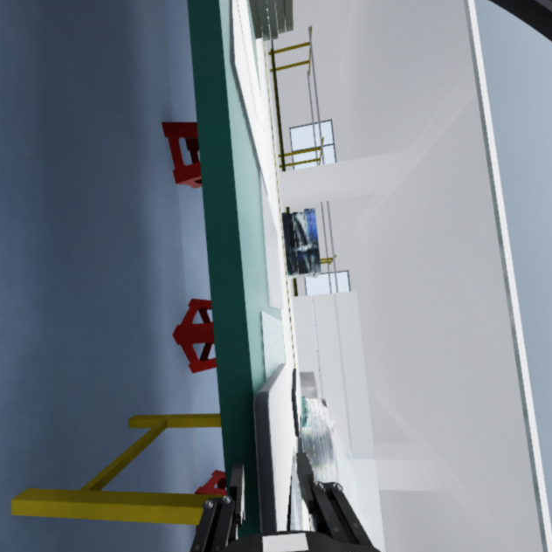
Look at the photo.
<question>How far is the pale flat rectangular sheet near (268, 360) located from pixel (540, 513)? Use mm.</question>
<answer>740</answer>
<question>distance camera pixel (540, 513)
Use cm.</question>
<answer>50.9</answer>
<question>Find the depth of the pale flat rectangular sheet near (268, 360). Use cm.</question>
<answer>26.0</answer>
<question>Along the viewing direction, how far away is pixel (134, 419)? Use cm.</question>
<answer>95.1</answer>
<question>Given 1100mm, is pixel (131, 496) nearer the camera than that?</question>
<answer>Yes</answer>
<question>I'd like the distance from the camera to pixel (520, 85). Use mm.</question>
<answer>612</answer>
